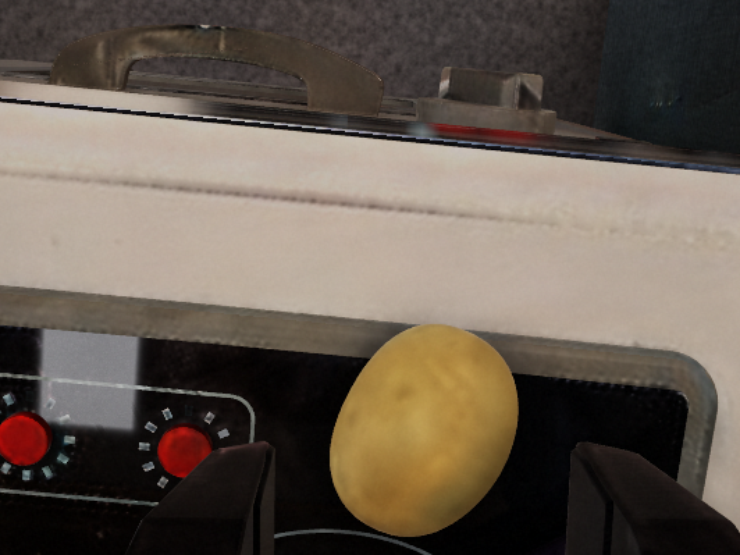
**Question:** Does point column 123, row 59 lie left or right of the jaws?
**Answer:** left

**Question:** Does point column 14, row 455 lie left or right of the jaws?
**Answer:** left

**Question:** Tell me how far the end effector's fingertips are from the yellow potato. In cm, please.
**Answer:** 1.6 cm

